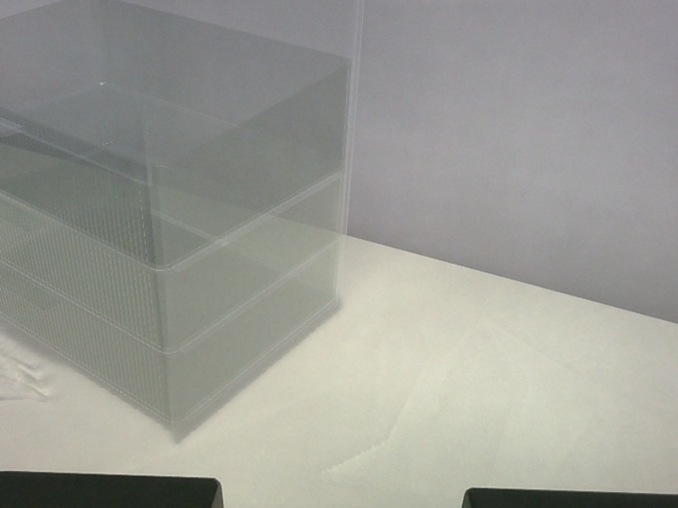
- I'd like the distance from the camera to the surface at x=392, y=487. Answer in m. Just the number.
= 0.366
- distance from the surface at x=592, y=138 to the surface at x=534, y=271 (m)? Just the number.
= 0.120
- Estimate the distance from the camera to the surface at x=592, y=138. Answer in m. Just the number.
= 0.493
